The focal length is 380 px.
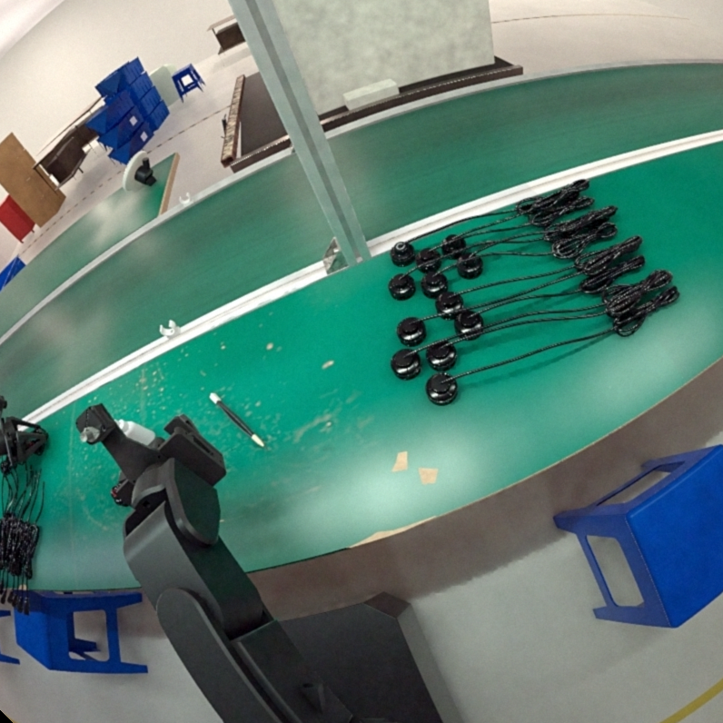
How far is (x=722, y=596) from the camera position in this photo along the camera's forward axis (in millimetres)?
614

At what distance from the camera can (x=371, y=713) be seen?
2.071 ft

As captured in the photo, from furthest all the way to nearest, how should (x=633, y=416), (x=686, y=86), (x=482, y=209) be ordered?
(x=686, y=86) > (x=482, y=209) > (x=633, y=416)

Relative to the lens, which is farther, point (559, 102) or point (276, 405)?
point (559, 102)

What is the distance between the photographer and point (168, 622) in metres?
0.187

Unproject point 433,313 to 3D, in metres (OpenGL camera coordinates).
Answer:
(0.099, 0.065, -0.507)

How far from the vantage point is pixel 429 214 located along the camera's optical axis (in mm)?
600

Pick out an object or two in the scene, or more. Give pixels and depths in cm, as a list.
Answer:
- stool (682, 554): 45.0 cm

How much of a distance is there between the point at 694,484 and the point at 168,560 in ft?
2.685

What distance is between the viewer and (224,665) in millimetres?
172

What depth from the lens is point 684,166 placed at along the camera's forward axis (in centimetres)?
48.9

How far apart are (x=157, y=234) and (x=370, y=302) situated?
26.13 inches

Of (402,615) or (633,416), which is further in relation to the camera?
(402,615)

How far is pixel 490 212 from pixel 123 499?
0.638 meters

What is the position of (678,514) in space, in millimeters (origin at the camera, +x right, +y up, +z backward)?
(576, -305, -486)

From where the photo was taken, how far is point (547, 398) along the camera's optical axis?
0.411 meters

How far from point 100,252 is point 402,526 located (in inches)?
43.31

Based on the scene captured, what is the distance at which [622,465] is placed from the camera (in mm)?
931
